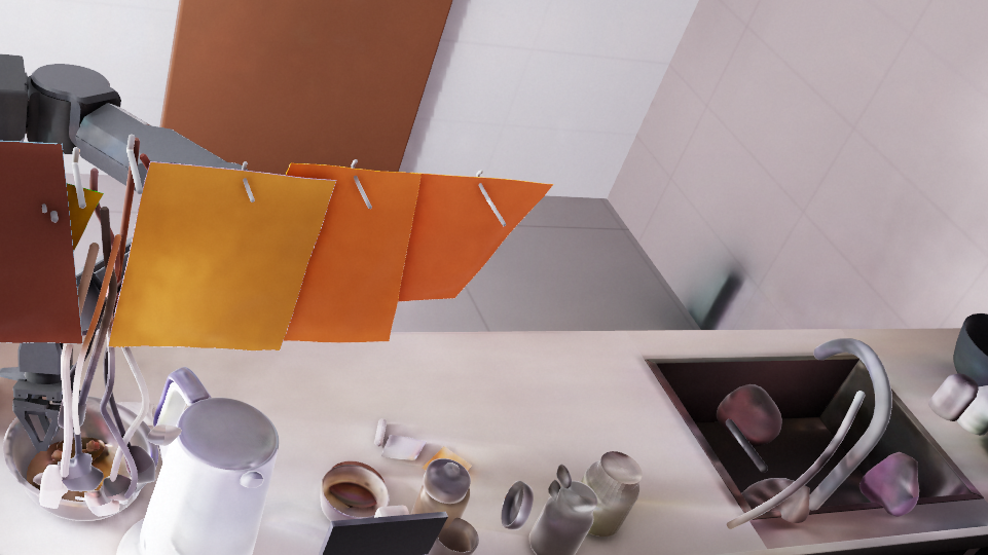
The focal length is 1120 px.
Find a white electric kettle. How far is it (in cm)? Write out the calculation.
Position in the image: (216, 534)
Endpoints: (160, 470), (266, 496)
Size in the image = sqrt((266 - 160)^2 + (496 - 470)^2) = 109 px
True size: about 14.3 cm
Depth = focal length * true size / size in the image = 1120 * 14.3 / 109 = 146.9 cm
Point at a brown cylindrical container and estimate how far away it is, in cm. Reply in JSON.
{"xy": [445, 491], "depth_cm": 162.2}
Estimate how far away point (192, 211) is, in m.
1.073
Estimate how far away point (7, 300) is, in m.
1.042
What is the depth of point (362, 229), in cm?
116.9
